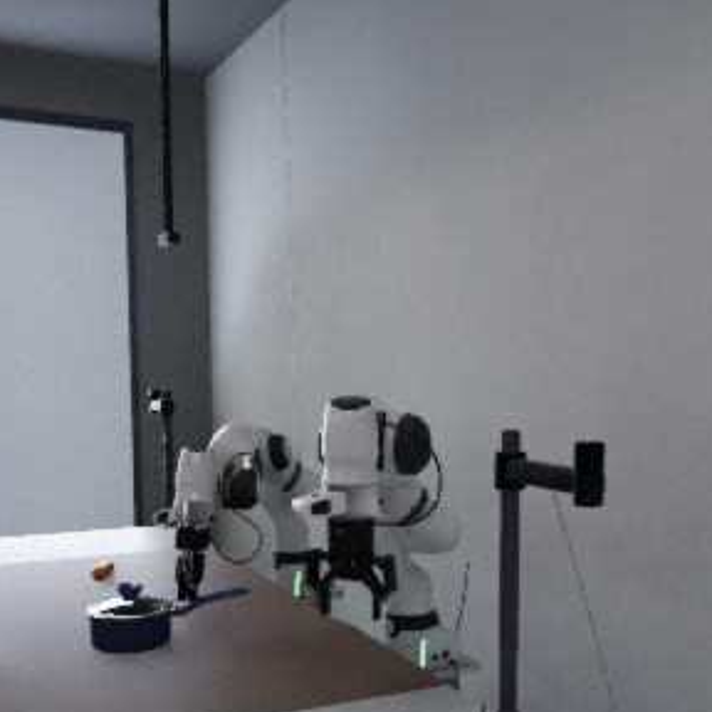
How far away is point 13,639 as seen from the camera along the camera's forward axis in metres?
2.144

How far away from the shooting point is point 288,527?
9.587 feet

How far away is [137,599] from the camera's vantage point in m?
2.077

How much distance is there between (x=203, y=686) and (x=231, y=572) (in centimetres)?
99.9

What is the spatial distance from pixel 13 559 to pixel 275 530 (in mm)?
819

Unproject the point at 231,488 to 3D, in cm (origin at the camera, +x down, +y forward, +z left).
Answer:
(31.1, 224.2, 28.7)

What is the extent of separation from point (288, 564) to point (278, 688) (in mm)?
1154

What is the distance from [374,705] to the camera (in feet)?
5.467

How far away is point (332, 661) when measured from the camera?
192.5 cm

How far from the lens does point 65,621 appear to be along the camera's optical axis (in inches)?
89.86

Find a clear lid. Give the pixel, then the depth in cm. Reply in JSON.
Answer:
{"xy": [137, 606], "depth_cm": 203.8}

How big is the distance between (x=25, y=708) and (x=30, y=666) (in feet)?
0.827

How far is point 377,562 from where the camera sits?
147.5cm

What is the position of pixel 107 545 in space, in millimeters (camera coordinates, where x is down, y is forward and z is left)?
(640, 3257, 826)

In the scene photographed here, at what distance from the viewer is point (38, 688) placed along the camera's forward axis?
1.808 meters
